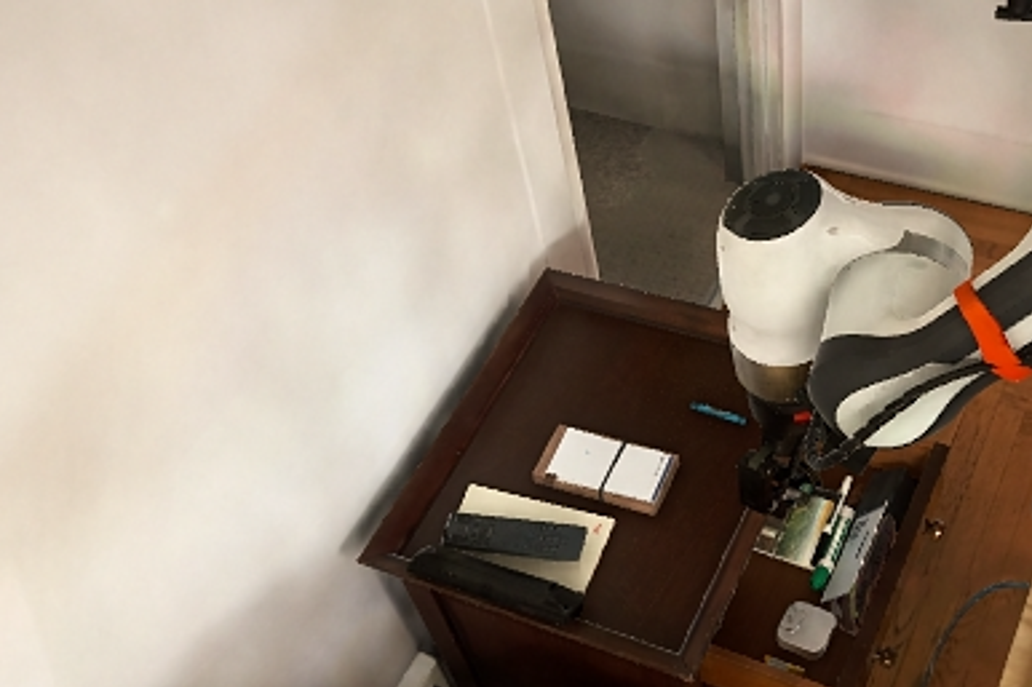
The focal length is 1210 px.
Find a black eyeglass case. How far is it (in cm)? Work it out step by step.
Pixel: (520, 597)
Endpoints: (414, 555), (582, 611)
Apparent size = √((582 - 414)² + (611 - 555)²) = 177 px
True size ≈ 20.8 cm
Depth = focal length × true size / apparent size = 1210 × 20.8 / 177 = 142.2 cm
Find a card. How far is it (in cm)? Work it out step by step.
Pixel: (848, 554)
Endpoints: (834, 598), (873, 508)
Apparent size = √((873 - 834)² + (598 - 508)²) = 98 px
True size ≈ 12.5 cm
Depth = focal length × true size / apparent size = 1210 × 12.5 / 98 = 154.3 cm
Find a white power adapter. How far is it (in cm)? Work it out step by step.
Pixel: (798, 624)
Endpoints: (783, 618), (828, 641)
Apparent size = √((828 - 783)² + (641 - 618)²) = 51 px
True size ≈ 5.9 cm
Depth = focal length × true size / apparent size = 1210 × 5.9 / 51 = 140.0 cm
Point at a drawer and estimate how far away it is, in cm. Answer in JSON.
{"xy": [830, 682], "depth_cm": 140.9}
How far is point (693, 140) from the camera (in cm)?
280.8
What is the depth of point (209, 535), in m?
1.221
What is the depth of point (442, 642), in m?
1.590
